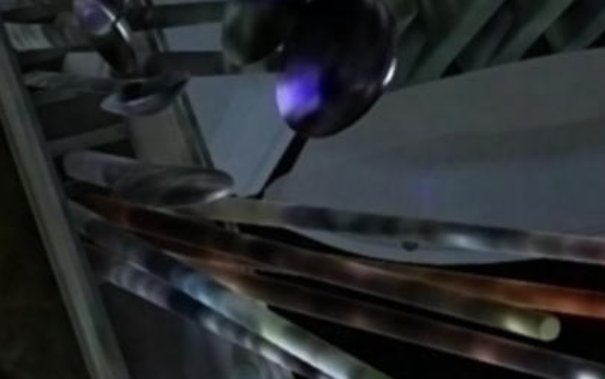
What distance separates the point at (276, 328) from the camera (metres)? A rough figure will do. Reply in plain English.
The point at (276, 328) lies at roughly 0.33 m from the camera.
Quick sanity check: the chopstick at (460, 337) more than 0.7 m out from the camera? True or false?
False.
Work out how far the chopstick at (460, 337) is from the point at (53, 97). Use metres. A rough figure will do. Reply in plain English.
In the real scene, the chopstick at (460, 337) and the point at (53, 97) are separated by 0.25 m, point to point.
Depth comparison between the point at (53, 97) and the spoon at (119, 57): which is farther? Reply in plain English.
Comparing the spoon at (119, 57) and the point at (53, 97), the more distant object is the point at (53, 97).
